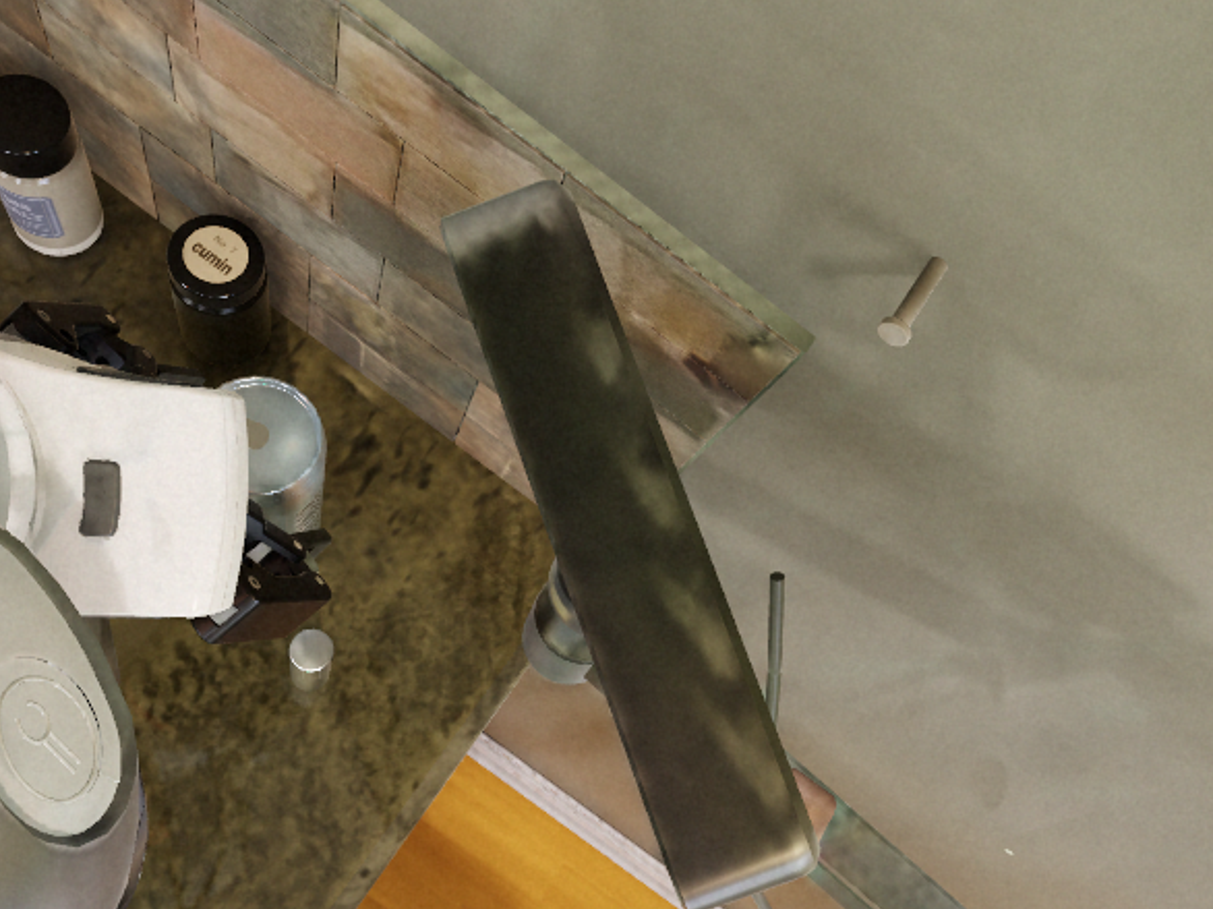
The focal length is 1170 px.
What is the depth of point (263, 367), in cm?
66.4
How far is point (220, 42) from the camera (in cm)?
47.2
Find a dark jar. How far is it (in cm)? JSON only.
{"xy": [212, 332], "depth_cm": 61.3}
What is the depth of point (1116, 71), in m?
0.271
